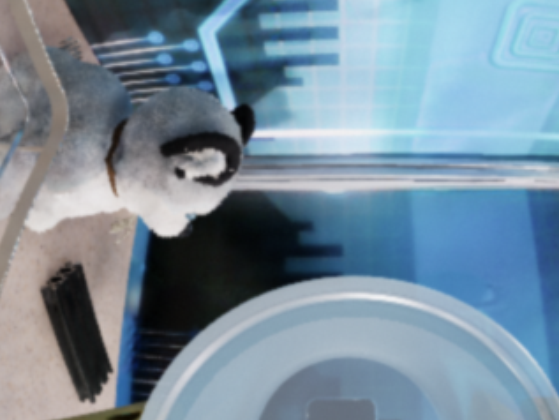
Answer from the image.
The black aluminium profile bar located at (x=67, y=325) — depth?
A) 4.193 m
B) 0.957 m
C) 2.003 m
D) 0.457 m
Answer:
D
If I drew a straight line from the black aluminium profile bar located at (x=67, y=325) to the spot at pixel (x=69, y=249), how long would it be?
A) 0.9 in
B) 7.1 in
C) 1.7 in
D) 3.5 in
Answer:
D
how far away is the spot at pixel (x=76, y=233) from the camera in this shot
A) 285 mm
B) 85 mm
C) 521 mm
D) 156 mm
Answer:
C
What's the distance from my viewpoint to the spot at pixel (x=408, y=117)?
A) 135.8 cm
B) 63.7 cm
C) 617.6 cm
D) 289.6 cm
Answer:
B
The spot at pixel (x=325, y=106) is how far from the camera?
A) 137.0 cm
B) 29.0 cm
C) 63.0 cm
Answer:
C
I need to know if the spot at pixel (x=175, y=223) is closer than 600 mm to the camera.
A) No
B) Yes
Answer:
B
